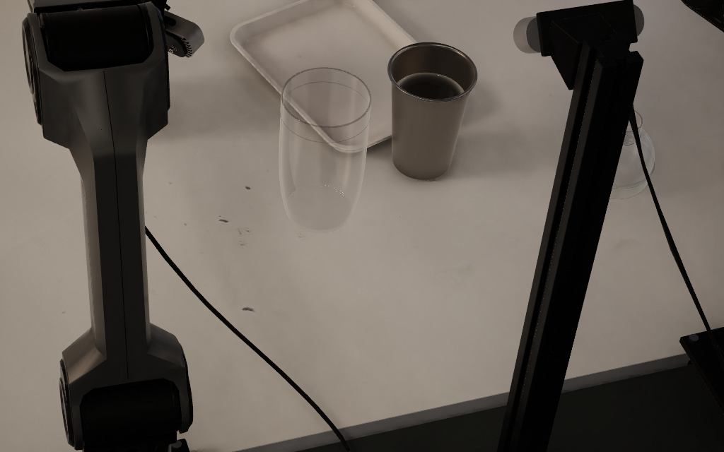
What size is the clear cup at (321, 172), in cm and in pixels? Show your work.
Actual size ≈ 16.7 cm
Opposite edges: (318, 232), (327, 67)
Apparent size = √((327 − 318)² + (232 − 67)²) = 165 px
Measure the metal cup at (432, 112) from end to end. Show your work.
Actual size ≈ 14.1 cm
Opposite edges: (432, 42), (432, 178)
Apparent size = 178 − 42 = 136 px
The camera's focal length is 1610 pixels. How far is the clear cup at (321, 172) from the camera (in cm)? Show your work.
Depth = focal length × actual size / apparent size = 1610 × 16.7 / 165 = 163.0 cm
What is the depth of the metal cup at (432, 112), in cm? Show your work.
Depth = focal length × actual size / apparent size = 1610 × 14.1 / 136 = 166.9 cm
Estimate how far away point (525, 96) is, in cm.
177.7
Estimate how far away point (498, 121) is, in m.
1.745
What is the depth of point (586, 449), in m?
1.461
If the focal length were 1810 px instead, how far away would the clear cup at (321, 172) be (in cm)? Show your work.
Depth = focal length × actual size / apparent size = 1810 × 16.7 / 165 = 183.2 cm
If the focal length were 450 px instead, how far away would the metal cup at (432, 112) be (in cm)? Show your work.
Depth = focal length × actual size / apparent size = 450 × 14.1 / 136 = 46.7 cm
